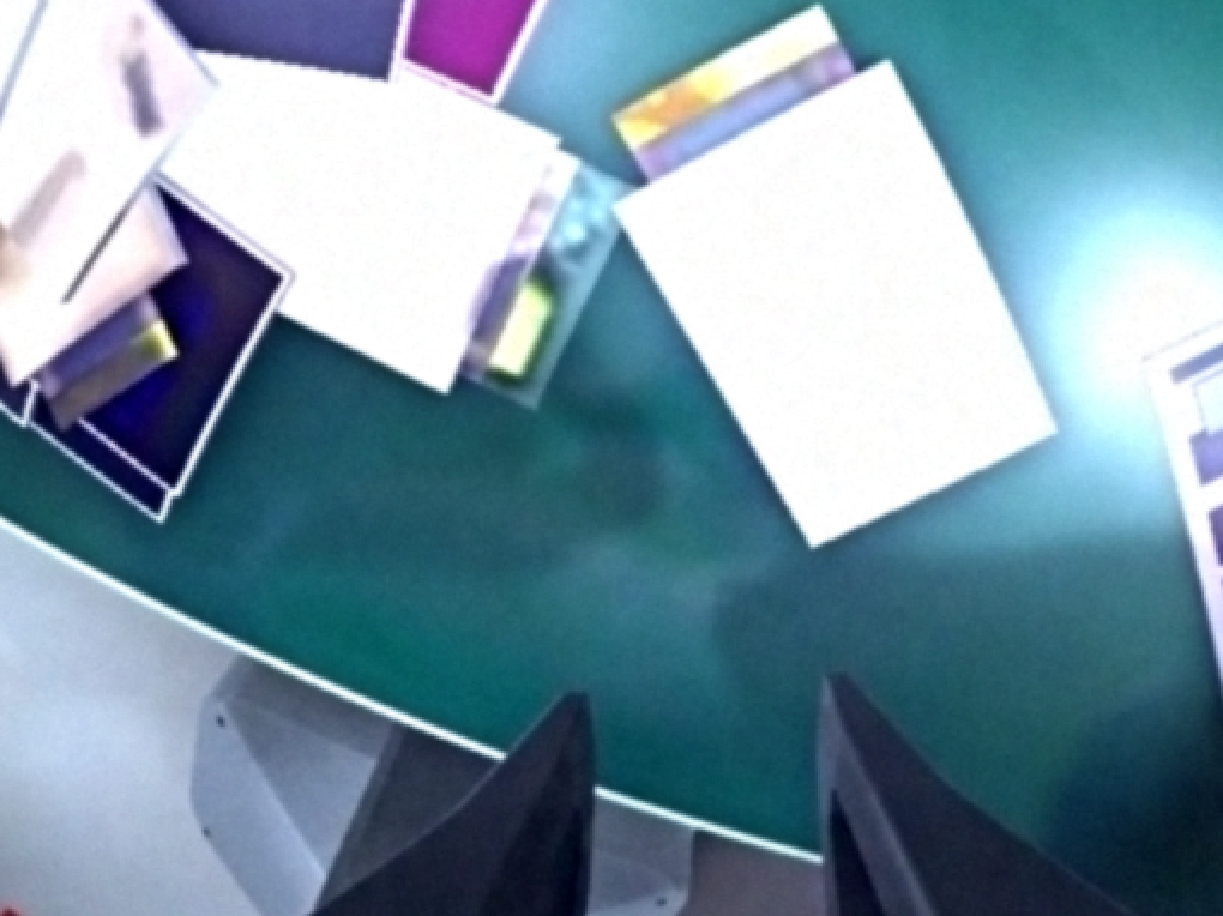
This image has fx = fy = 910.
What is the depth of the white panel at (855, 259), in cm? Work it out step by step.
Real size: about 4.4 cm
Edge pixels: (690, 342), (961, 206)
Size in the image = sqrt((961 - 690)^2 + (342 - 206)^2) = 303 px
Depth = focal length * real size / size in the image = 910 * 4.4 / 303 = 13.2 cm
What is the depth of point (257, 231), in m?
0.127
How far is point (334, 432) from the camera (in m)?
0.145
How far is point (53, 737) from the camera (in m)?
1.229
